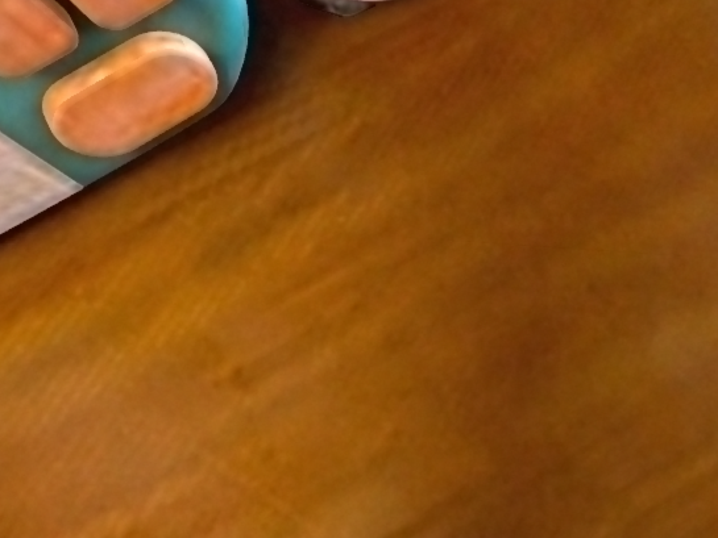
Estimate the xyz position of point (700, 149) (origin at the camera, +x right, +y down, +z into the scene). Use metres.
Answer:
(0.096, -0.034, 0.116)

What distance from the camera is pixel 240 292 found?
13.8 centimetres

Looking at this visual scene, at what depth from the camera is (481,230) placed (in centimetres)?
12.6

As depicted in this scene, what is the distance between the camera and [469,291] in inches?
4.77

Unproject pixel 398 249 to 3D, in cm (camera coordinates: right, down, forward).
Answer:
(1.3, -0.4, 13.0)

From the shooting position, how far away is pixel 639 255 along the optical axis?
112 millimetres

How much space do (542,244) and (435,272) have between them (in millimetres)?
30

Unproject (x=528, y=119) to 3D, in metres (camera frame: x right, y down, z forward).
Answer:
(0.051, -0.043, 0.133)

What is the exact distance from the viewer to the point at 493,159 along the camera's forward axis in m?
0.132

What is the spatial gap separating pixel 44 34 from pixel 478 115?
95 mm

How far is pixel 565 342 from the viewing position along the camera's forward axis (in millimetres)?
110

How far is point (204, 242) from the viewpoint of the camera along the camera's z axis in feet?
0.479

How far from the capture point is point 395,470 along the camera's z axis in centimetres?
11.1

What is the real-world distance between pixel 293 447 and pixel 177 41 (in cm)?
9.6

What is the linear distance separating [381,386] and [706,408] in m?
0.081

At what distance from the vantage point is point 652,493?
0.092 meters
